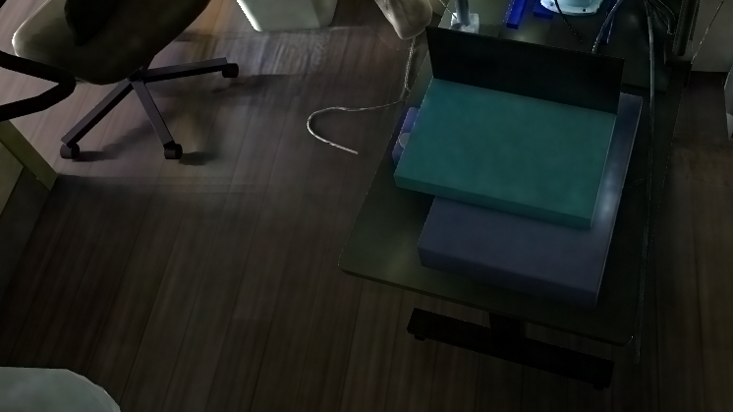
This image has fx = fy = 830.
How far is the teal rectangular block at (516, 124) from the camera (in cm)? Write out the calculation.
True size ≈ 40.4 cm
Endpoints: (420, 105), (610, 144)
Size in pixels = sqrt((610 - 420)^2 + (144 - 105)^2) = 194 px
Distance from the camera = focal length * true size / size in pixels = 830 * 40.4 / 194 = 172.8 cm
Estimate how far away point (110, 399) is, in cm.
190.8
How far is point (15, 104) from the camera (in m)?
2.213
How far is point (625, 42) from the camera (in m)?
1.996
